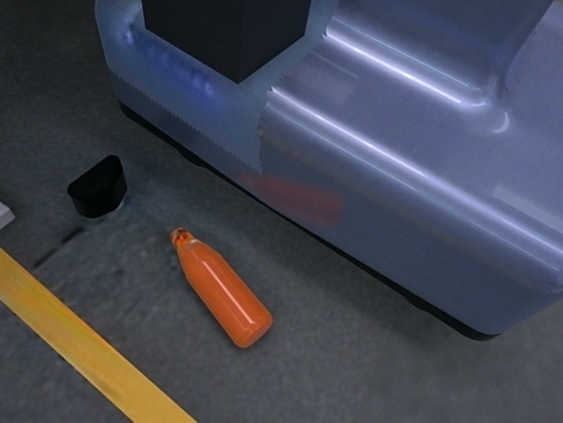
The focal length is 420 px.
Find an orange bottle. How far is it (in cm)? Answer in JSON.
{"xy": [247, 310], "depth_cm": 57.3}
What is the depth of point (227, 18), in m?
0.419
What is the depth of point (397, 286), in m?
0.585
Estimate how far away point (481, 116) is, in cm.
52.5
